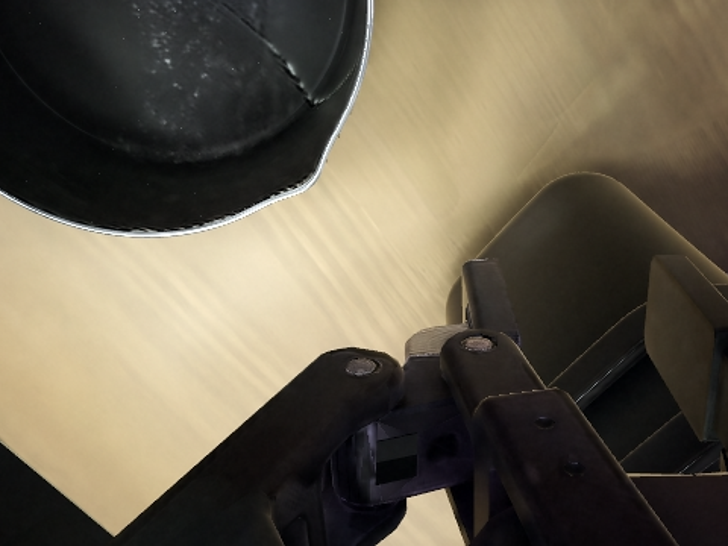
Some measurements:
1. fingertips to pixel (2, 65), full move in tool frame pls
Left by 20 cm, up by 2 cm, forward by 18 cm.
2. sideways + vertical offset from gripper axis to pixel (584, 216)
Right by 3 cm, down by 3 cm.
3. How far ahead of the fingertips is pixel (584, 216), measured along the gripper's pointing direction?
14 cm.
